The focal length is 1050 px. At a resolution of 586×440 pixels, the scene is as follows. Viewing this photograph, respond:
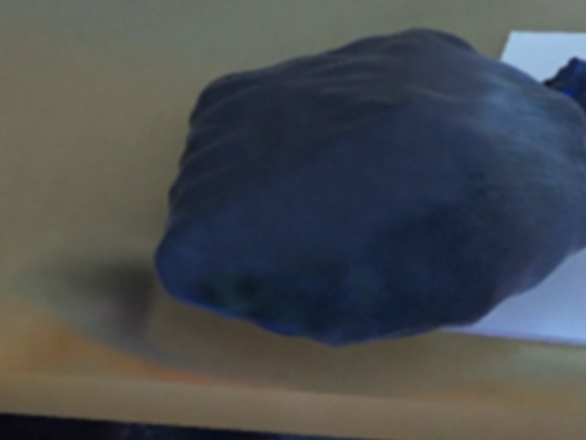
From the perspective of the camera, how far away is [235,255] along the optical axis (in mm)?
272

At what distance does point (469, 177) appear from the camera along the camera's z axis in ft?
0.969

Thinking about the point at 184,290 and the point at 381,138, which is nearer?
the point at 184,290

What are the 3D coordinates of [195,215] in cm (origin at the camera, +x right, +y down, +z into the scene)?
(-2.6, -0.1, 28.6)

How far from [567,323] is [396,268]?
0.061m

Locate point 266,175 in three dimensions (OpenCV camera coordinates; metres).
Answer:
(-0.007, -0.012, 0.296)

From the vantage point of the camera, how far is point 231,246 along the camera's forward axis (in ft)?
0.900

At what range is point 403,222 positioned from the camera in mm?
278

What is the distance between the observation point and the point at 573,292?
12.10 inches

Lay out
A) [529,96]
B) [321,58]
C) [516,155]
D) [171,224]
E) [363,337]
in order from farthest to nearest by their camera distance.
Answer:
[321,58] → [529,96] → [516,155] → [171,224] → [363,337]

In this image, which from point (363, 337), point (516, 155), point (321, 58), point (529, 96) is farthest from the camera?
point (321, 58)

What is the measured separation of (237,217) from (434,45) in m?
0.141

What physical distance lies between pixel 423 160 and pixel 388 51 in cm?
9.2

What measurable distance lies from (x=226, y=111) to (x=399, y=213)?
83mm

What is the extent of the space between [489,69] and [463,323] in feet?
0.426

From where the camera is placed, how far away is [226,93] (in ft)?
1.160

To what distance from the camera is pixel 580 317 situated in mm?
297

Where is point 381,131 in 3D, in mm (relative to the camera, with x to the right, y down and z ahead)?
(26, -26, 306)

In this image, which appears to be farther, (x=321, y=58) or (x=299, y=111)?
(x=321, y=58)

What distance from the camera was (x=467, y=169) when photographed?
299mm

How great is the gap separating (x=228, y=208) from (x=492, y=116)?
9.5cm

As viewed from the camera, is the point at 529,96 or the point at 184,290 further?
the point at 529,96

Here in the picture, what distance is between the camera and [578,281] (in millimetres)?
312
